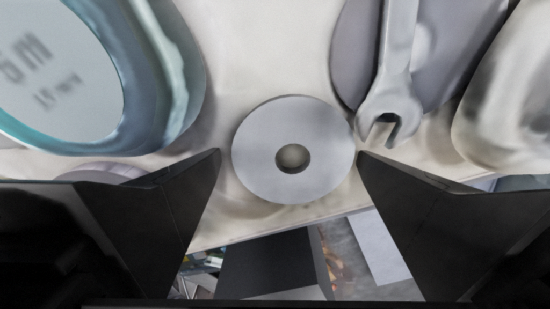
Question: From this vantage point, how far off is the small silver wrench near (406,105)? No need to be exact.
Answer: 8cm

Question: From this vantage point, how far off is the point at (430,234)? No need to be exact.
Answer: 6cm

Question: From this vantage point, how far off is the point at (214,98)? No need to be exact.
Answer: 10cm

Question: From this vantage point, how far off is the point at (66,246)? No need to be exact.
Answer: 4cm

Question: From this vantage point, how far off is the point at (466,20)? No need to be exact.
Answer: 7cm

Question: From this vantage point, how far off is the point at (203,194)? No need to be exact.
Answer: 9cm

